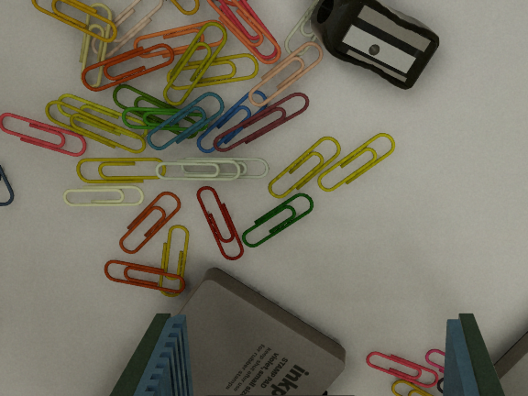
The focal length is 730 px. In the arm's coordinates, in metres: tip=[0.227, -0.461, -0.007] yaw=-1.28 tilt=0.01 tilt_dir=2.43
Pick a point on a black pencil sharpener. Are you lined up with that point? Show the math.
Black pencil sharpener: at (382, 34)
Spot straight below the gripper: (326, 232)
Error right in the picture ~ 0.018 m
Error up in the picture ~ 0.070 m
Picture right, in the arm's axes = (cos(yaw), sin(yaw)) = (cos(-1.28), sin(-1.28)) = (0.287, -0.958)
Picture up, in the arm's axes = (-sin(yaw), cos(yaw)) = (0.958, 0.287)
Move = error right * picture right + error up * picture up = 0.018 * (0.287, -0.958) + 0.070 * (0.958, 0.287) = (0.072, 0.003) m
Goal = tip + move = (0.227, -0.461) + (0.072, 0.003) = (0.299, -0.458) m
Distance to move = sqrt(0.072**2 + 0.003**2) = 0.072 m
Lined up (within 0.02 m)? 0.072 >= 0.02, so no
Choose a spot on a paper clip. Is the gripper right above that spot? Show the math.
Paper clip: at (252, 137)
Spot straight below the gripper: (326, 232)
Error right in the picture ~ -0.023 m
Error up in the picture ~ 0.035 m
Picture right, in the arm's axes = (cos(yaw), sin(yaw)) = (cos(-1.28), sin(-1.28)) = (0.287, -0.958)
Picture up, in the arm's axes = (-sin(yaw), cos(yaw)) = (0.958, 0.287)
Move = error right * picture right + error up * picture up = -0.023 * (0.287, -0.958) + 0.035 * (0.958, 0.287) = (0.027, 0.032) m
Goal = tip + move = (0.227, -0.461) + (0.027, 0.032) = (0.254, -0.429) m
Distance to move = sqrt(0.027**2 + 0.032**2) = 0.042 m
Lined up (within 0.02 m)? 0.042 >= 0.02, so no
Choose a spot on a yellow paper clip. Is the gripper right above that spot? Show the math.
Yellow paper clip: at (364, 170)
Spot straight below the gripper: (326, 232)
Error right in the picture ~ 0.013 m
Error up in the picture ~ 0.023 m
Picture right, in the arm's axes = (cos(yaw), sin(yaw)) = (cos(-1.28), sin(-1.28)) = (0.287, -0.958)
Picture up, in the arm's axes = (-sin(yaw), cos(yaw)) = (0.958, 0.287)
Move = error right * picture right + error up * picture up = 0.013 * (0.287, -0.958) + 0.023 * (0.958, 0.287) = (0.026, -0.006) m
Goal = tip + move = (0.227, -0.461) + (0.026, -0.006) = (0.253, -0.467) m
Distance to move = sqrt(0.026**2 + (-0.006)**2) = 0.027 m
Lined up (within 0.02 m)? 0.027 >= 0.02, so no
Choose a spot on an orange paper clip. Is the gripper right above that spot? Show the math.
Orange paper clip: at (154, 285)
Spot straight below the gripper: (326, 232)
Error right in the picture ~ -0.059 m
Error up in the picture ~ -0.019 m
Picture right, in the arm's axes = (cos(yaw), sin(yaw)) = (cos(-1.28), sin(-1.28)) = (0.287, -0.958)
Picture up, in the arm's axes = (-sin(yaw), cos(yaw)) = (0.958, 0.287)
Move = error right * picture right + error up * picture up = -0.059 * (0.287, -0.958) + (-0.019) * (0.958, 0.287) = (-0.035, 0.051) m
Goal = tip + move = (0.227, -0.461) + (-0.035, 0.051) = (0.192, -0.410) m
Distance to move = sqrt((-0.035)**2 + 0.051**2) = 0.062 m
Lined up (within 0.02 m)? 0.062 >= 0.02, so no
